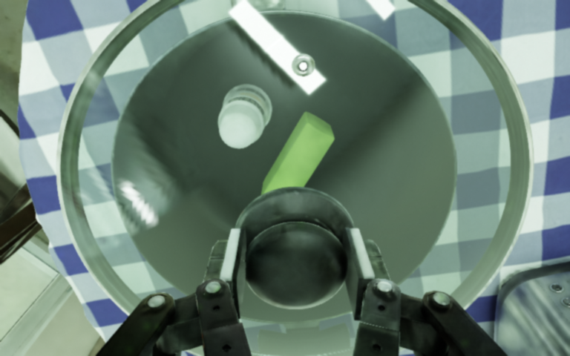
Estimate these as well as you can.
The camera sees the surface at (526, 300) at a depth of 38.5 cm.
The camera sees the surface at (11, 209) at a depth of 76.1 cm.
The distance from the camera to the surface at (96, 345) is 110.0 cm.
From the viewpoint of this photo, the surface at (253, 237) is 17.8 cm away.
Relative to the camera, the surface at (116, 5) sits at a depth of 31.8 cm.
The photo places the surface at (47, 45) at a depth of 33.2 cm.
